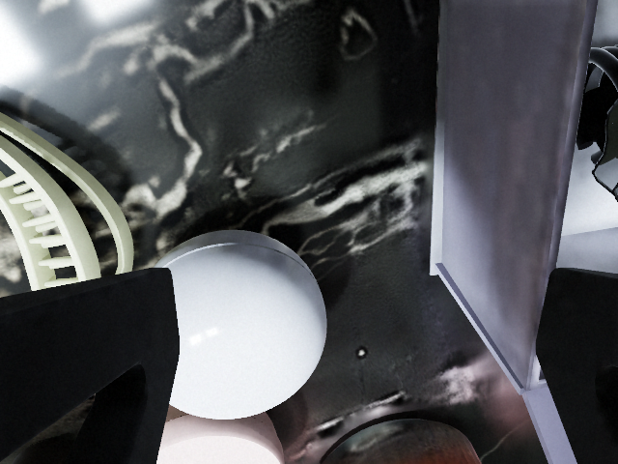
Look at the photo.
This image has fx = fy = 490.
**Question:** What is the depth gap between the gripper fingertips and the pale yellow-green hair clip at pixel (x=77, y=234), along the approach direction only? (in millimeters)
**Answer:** 43 mm

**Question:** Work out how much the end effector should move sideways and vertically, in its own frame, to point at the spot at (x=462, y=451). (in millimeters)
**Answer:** right by 51 mm; down by 111 mm

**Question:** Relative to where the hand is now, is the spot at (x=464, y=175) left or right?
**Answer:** right

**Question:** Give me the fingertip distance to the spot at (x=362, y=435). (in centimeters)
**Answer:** 13.8 cm

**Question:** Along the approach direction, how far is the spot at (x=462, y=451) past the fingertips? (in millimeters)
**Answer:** 79 mm

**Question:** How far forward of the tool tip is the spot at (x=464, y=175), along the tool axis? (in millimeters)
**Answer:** 63 mm

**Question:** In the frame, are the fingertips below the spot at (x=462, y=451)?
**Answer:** no

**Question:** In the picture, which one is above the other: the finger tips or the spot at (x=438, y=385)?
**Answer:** the finger tips

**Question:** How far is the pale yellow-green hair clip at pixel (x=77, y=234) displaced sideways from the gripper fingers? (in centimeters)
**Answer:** left by 6.0 cm

